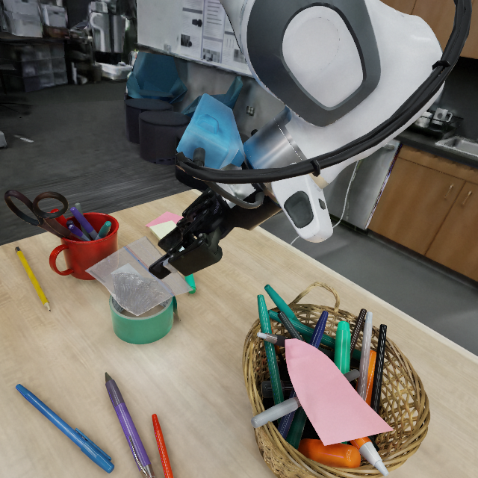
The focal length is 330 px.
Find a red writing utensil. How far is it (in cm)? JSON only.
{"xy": [160, 435], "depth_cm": 34.5}
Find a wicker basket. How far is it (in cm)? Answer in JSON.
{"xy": [396, 455], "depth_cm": 25.3}
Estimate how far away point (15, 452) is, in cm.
32.4
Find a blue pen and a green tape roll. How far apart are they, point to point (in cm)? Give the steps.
Blue pen: pixel (92, 453), depth ≈ 32.3 cm
Green tape roll: pixel (156, 326), depth ≈ 43.6 cm
Offset in the image plane ≈ 10.0 cm
Depth offset = 43.6 − 32.3 = 11.3 cm
Straight-line distance = √(offset in the image plane² + depth offset²) = √(10.0² + 11.3²) = 15.1 cm
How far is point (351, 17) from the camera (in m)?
0.221
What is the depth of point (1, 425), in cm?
34.2
